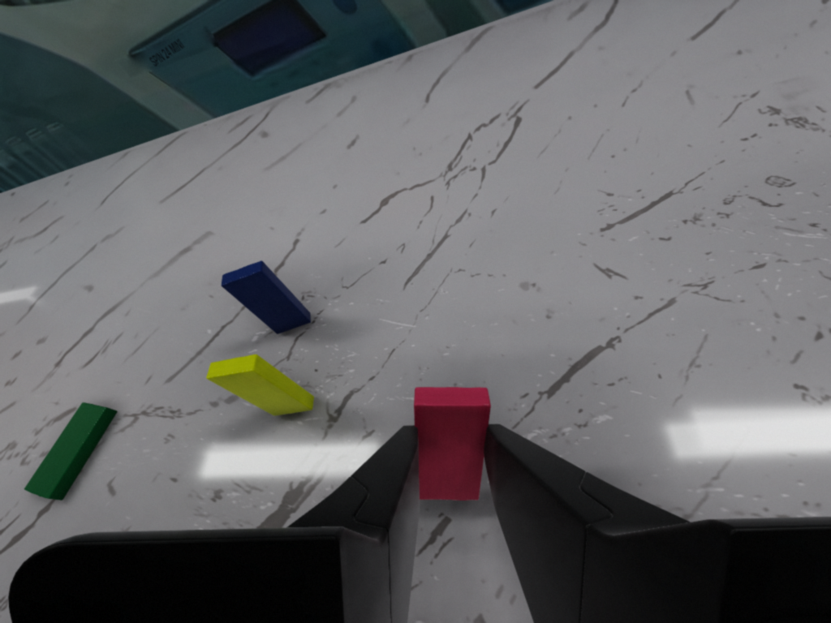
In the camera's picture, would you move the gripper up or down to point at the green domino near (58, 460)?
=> down
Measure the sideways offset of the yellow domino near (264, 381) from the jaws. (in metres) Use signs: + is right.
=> -0.064
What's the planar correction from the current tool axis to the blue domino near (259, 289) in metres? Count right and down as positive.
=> [-0.077, -0.035]
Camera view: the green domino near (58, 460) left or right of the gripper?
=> left
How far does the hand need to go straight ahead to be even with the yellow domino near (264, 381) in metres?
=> 0.037
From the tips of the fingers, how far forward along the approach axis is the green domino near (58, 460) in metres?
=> 0.072
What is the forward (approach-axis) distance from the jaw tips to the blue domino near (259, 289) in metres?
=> 0.071
